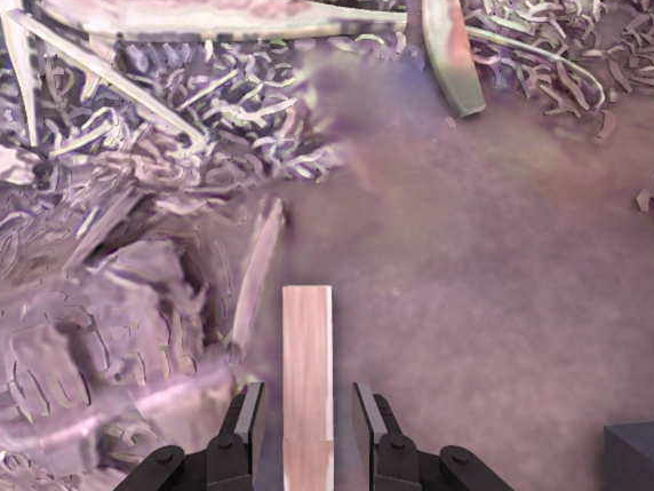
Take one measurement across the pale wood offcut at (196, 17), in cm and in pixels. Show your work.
Actual span ≈ 26.4 cm
Edges: (48, 16), (406, 20)
Apparent span = sqrt((406 - 48)^2 + (20 - 16)^2) = 358 px
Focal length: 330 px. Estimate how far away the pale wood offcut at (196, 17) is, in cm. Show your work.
Distance = focal length * actual span / apparent span = 330 * 26.4 / 358 = 24.3 cm
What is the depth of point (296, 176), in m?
0.21
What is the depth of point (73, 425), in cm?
16.8
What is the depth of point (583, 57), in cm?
21.7
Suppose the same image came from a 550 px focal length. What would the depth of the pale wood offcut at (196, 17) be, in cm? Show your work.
Distance = focal length * actual span / apparent span = 550 * 26.4 / 358 = 40.6 cm
